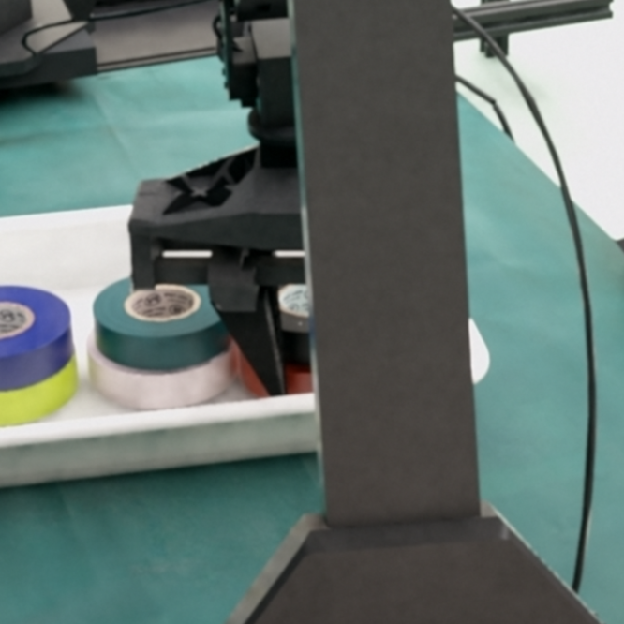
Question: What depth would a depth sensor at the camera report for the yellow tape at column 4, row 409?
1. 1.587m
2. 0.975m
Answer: 2.

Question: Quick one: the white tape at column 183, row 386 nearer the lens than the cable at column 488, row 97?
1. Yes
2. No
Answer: 1.

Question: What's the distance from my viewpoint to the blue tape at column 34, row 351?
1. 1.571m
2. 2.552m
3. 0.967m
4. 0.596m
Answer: 3.

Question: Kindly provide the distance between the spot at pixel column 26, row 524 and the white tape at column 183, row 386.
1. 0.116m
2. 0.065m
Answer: 1.

